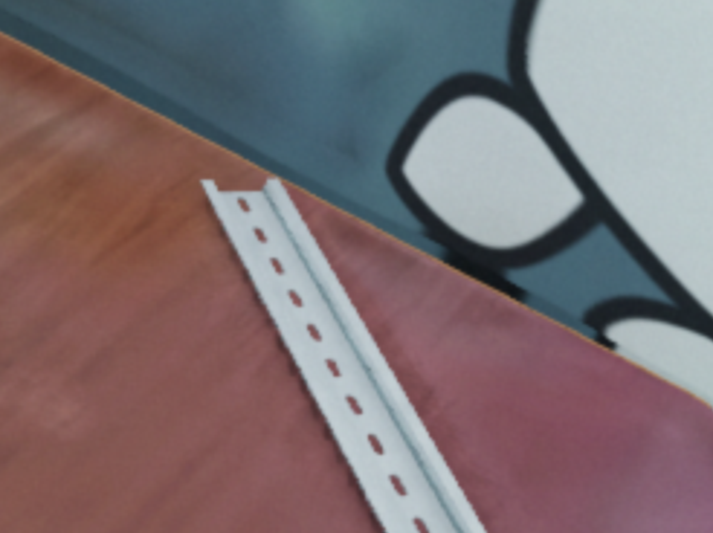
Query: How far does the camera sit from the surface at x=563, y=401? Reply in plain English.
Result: The camera is separated from the surface at x=563, y=401 by 21.7 in.
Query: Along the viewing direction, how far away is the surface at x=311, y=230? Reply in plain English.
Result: Looking through the camera, the surface at x=311, y=230 is about 23.5 in away.
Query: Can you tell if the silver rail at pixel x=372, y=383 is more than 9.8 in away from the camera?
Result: Yes.
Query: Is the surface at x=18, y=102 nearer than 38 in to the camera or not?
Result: Yes.
